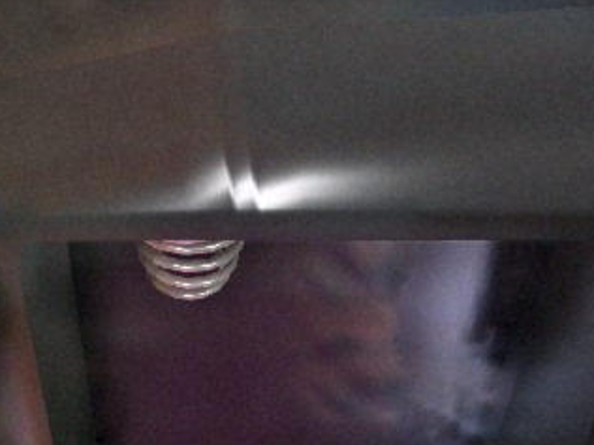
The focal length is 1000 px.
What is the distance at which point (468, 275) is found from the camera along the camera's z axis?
2.68 inches

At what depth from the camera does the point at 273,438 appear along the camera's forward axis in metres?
0.080

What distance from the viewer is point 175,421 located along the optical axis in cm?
7.8

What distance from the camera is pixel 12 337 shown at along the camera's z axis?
53mm

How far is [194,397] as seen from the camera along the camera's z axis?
7.6 cm

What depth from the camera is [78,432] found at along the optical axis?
0.229 feet

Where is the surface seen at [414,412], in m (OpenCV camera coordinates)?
(0.009, 0.014, 0.079)

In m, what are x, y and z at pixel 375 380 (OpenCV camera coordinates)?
(0.006, 0.012, 0.076)

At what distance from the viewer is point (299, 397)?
0.252ft

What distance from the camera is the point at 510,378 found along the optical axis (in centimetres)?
7.6

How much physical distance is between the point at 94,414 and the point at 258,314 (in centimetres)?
1.7

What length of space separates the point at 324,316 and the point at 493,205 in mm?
25
